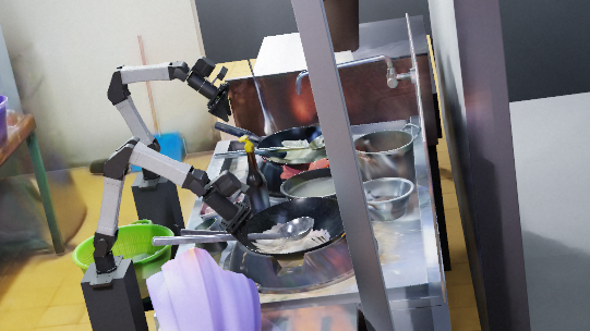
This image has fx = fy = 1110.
The plastic bag @ (x=192, y=282) — depth? Answer in a sentence.

It's about 2.77 meters away.

Does pixel (x=318, y=88) appear deeper in the image than the long silver metal ladle @ (x=290, y=232)? Yes or no?

No

Say which is nearer to the lens: pixel (x=202, y=65) or pixel (x=373, y=289). Answer in a sentence.

I'd say pixel (x=373, y=289).

Let me know whether pixel (x=326, y=198) is farther from the camera than 6 meters. Yes or no?

No

How distant is pixel (x=326, y=198) from the long silver metal ladle @ (x=290, y=232)? Tell me briefly.

Approximately 0.19 meters.

Depth reading at pixel (x=506, y=221)? Tell me briefly.

Looks like 3.41 meters.

What's the distance to pixel (x=318, y=231) from the camera position? Answer in a sentence.

The camera is 3.64 meters from pixel (x=318, y=231).

Report the depth value at pixel (x=197, y=189). Answer in a sentence.

The camera is 3.37 meters from pixel (x=197, y=189).

